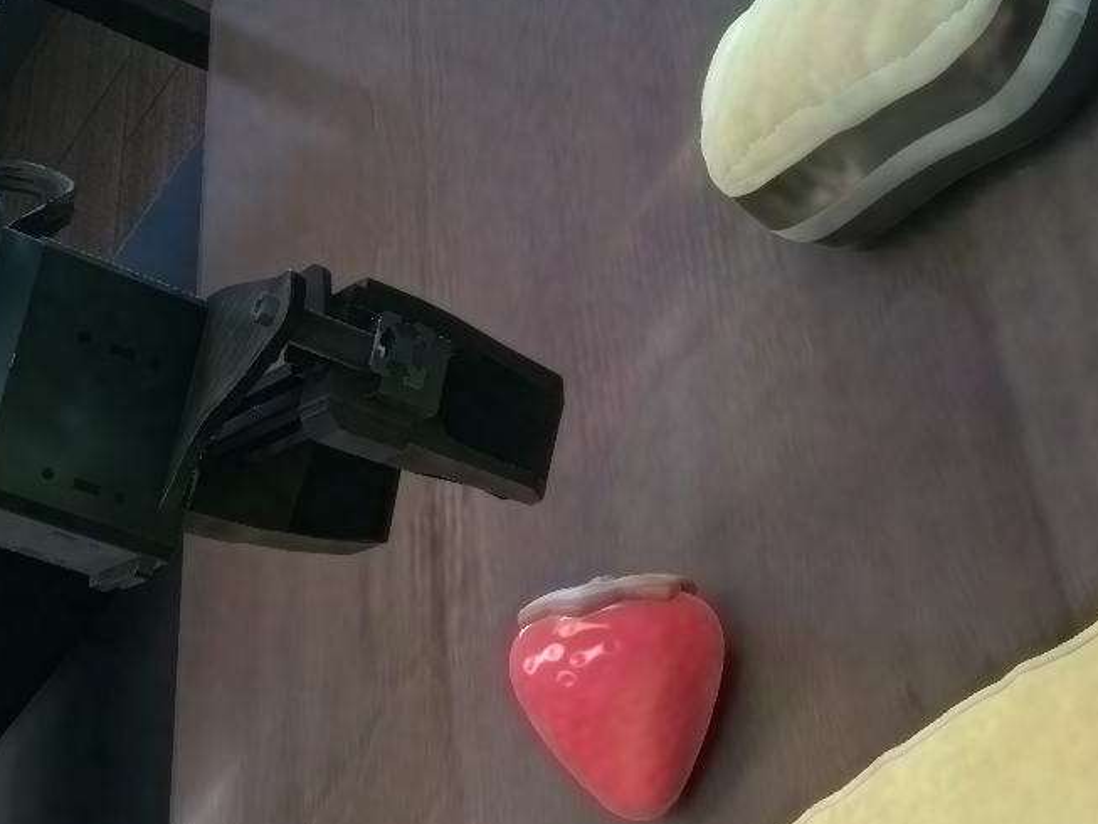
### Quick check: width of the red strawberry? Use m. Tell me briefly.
The red strawberry measures 0.040 m across.

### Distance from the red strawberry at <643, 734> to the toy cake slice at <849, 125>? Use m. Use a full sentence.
The straight-line distance between the toy cake slice at <849, 125> and the red strawberry at <643, 734> is 0.120 m.

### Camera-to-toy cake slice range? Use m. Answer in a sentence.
The distance between the camera and the toy cake slice comes out to 0.431 m.

